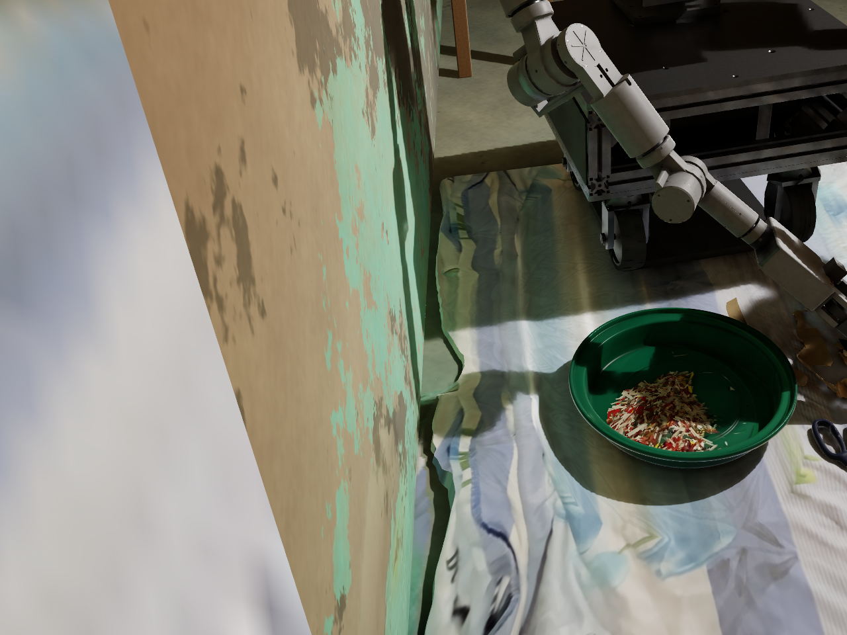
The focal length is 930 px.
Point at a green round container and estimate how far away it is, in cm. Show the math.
Position in the image: (593, 374)
Edges: (569, 387), (797, 387)
Apparent size = 797 - 569 = 228 px
Actual size ~ 35.3 cm
Depth = focal length * actual size / apparent size = 930 * 35.3 / 228 = 144.0 cm
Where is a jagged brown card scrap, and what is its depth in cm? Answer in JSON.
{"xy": [822, 356], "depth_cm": 152.8}
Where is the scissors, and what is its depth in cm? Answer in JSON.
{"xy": [840, 457], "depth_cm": 138.4}
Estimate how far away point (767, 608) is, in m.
1.209
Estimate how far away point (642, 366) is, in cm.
160.7
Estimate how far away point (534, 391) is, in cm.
158.4
